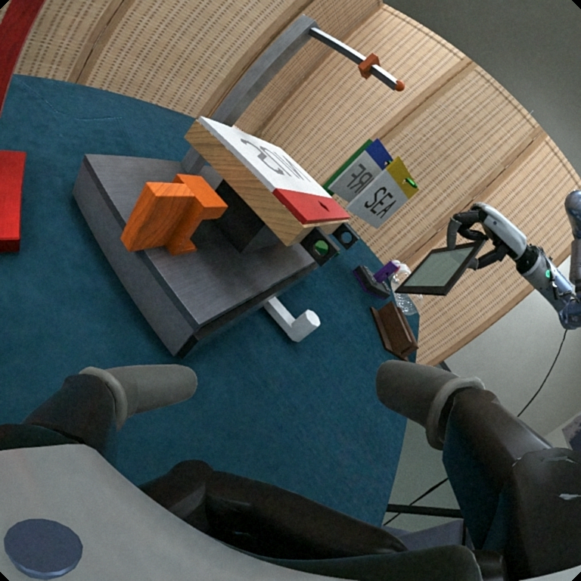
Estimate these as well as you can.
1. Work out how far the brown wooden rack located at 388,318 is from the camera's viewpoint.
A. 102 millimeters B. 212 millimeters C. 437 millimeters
C
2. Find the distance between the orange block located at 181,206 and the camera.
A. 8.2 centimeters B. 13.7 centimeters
B
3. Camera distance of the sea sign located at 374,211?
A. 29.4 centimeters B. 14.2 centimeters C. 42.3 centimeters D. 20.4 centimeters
C
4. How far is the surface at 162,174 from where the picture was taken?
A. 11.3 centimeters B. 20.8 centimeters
B
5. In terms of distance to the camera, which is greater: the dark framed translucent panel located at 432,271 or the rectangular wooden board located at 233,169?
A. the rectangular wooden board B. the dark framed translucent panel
B
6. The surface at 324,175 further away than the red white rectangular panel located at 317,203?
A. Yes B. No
A
